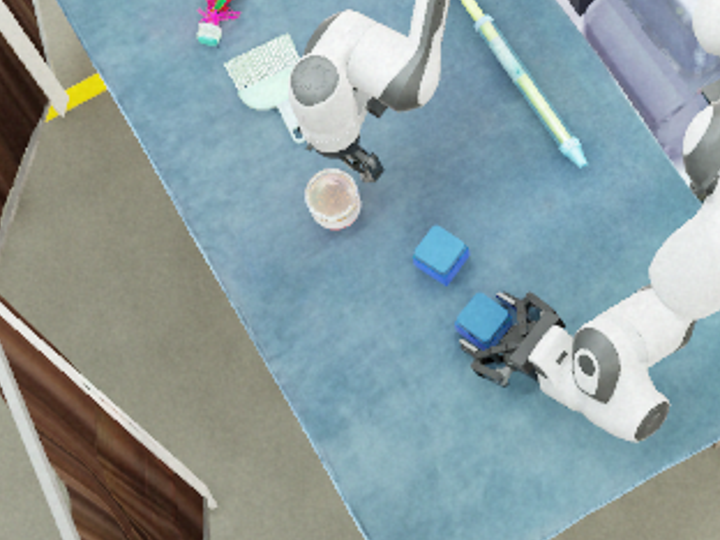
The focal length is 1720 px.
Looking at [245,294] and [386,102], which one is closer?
[386,102]

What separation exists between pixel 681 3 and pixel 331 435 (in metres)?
0.88

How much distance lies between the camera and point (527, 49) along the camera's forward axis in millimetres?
2801

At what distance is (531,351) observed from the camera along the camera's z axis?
2.50 meters

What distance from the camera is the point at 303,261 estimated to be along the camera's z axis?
107.69 inches

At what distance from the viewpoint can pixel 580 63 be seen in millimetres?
2784

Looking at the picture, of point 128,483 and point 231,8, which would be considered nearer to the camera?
point 128,483

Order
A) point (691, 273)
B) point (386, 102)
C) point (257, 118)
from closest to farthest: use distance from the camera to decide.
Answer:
1. point (691, 273)
2. point (386, 102)
3. point (257, 118)

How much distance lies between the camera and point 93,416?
2464 millimetres

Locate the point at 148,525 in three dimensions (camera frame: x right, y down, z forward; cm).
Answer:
(-33.3, 40.2, 270.8)

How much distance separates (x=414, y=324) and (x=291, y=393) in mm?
217

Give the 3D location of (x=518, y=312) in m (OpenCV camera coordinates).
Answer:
(0.235, 0.063, 2.616)

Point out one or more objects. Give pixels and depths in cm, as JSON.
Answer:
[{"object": "pale green hand brush", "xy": [252, 95], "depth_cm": 282.0}, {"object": "long yellow-green rod", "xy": [536, 100], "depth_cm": 274.2}]

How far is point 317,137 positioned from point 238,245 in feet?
1.18

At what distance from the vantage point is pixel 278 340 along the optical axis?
2.70 meters

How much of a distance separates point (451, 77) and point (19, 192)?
113.2 cm

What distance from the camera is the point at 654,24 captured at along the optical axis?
2.92 meters

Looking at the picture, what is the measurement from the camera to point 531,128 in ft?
9.05
